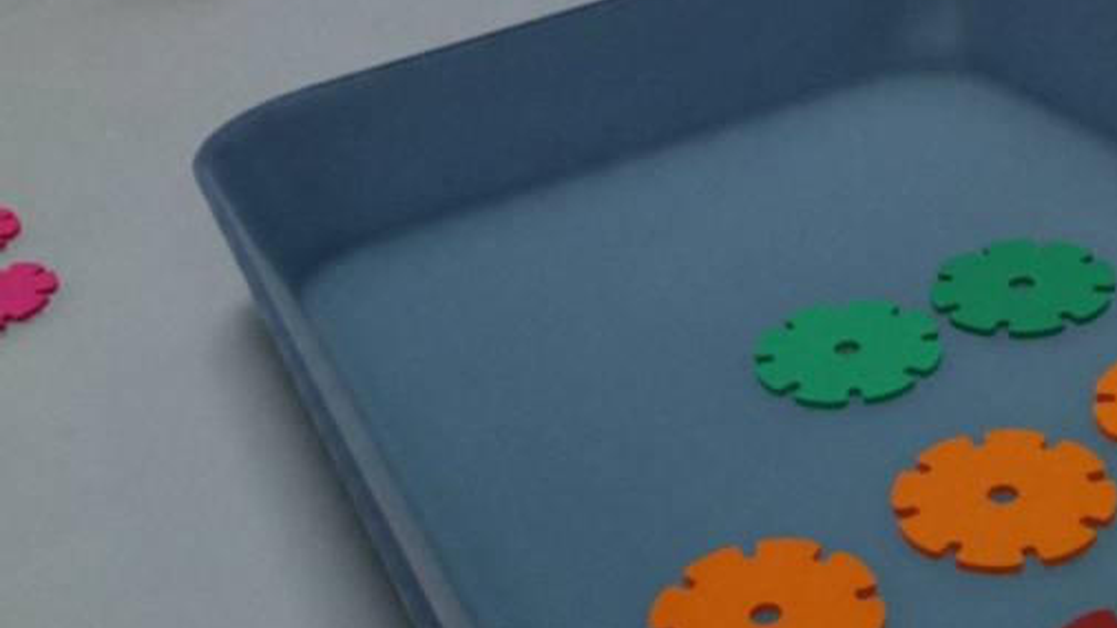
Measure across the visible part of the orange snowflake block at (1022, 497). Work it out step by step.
Physical size ≈ 3.2 cm
Edges: (900, 521), (1112, 481)
Size in pixels = √((1112 − 900)² + (521 − 481)²) = 216 px
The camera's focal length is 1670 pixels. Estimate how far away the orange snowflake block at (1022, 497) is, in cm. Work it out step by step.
Depth = focal length × physical size / size in pixels = 1670 × 3.2 / 216 = 24.7 cm
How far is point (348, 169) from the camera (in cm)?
35.7
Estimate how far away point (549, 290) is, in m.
0.333
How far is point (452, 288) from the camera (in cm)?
34.0
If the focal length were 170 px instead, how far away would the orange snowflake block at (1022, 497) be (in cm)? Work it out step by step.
Depth = focal length × physical size / size in pixels = 170 × 3.2 / 216 = 2.5 cm
